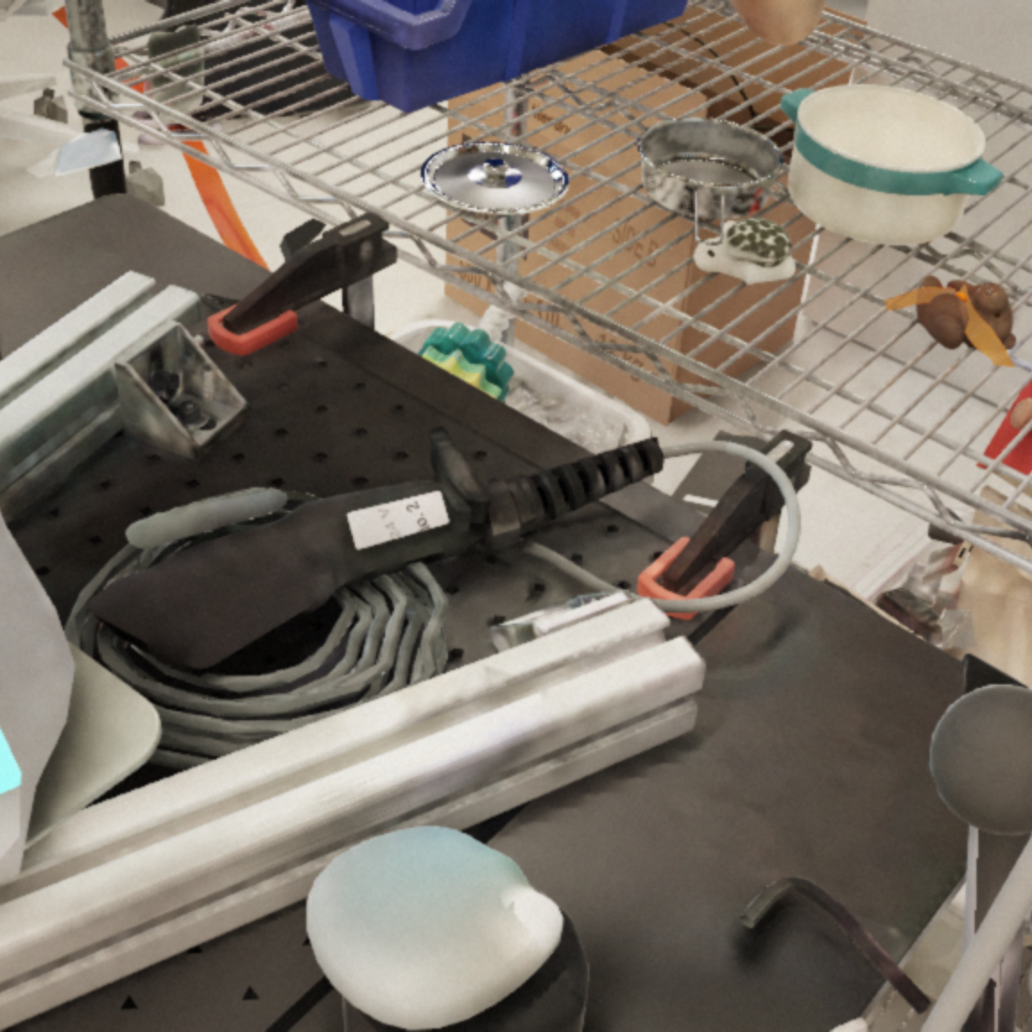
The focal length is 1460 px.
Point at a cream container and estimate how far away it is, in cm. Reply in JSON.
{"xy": [853, 142], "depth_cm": 103.6}
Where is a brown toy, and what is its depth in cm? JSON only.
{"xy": [988, 318], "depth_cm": 87.3}
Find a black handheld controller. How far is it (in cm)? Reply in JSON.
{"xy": [287, 554], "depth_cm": 55.0}
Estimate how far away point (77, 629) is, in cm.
53.2
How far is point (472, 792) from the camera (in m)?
0.508
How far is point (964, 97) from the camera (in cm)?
123.3
